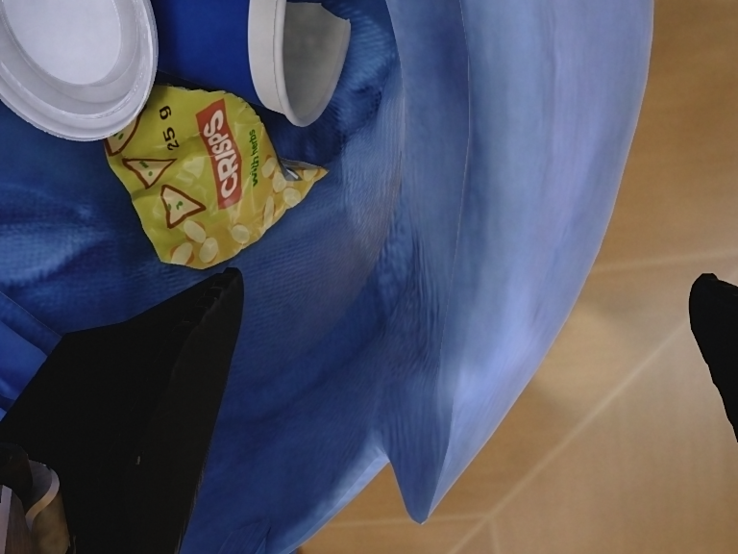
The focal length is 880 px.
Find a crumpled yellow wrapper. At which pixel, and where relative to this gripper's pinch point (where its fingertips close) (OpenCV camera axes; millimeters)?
(201,177), offset (-79, -40, 206)

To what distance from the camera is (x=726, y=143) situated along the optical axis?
374mm

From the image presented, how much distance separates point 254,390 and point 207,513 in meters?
0.046

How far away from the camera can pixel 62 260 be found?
1.107ft

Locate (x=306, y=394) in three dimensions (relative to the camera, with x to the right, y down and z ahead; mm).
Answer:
(-18, 33, 246)

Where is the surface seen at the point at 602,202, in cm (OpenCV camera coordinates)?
(4.6, -1.5, 17.4)

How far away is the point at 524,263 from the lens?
0.479ft

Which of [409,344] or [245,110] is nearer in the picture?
[409,344]

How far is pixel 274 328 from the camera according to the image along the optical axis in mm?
290

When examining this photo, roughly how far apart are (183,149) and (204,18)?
5.8 cm

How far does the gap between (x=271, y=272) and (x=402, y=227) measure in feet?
0.387

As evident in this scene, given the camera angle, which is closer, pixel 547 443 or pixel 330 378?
pixel 330 378

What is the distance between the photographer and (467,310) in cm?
14.7

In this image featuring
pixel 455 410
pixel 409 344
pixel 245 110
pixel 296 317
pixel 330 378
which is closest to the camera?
pixel 455 410

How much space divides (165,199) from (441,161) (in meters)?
0.165

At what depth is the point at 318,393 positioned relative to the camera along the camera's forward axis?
0.238 metres

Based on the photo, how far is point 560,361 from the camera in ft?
1.410

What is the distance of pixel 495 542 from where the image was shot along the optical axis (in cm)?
48.4
